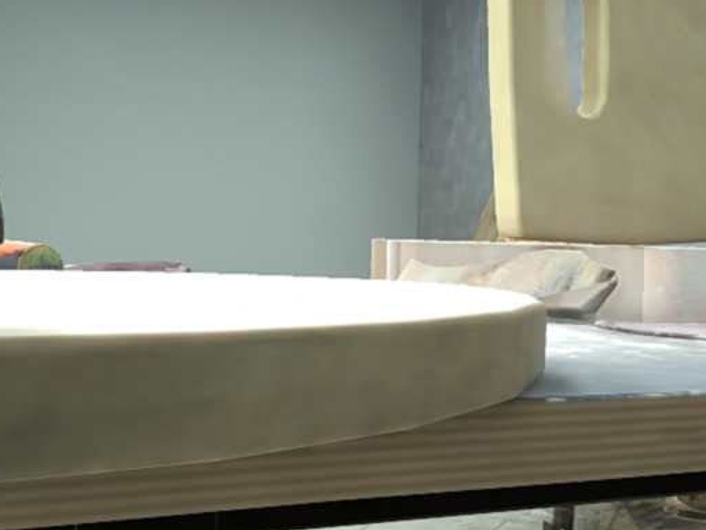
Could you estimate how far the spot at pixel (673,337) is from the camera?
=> 469 millimeters
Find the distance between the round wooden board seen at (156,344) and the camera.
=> 179 millimeters
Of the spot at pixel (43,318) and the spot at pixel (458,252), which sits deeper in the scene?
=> the spot at pixel (458,252)
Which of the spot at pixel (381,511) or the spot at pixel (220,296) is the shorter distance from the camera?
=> the spot at pixel (220,296)
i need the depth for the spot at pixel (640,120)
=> 621 millimeters
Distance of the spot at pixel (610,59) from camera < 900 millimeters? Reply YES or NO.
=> YES
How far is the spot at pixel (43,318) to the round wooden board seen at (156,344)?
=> 34 millimeters
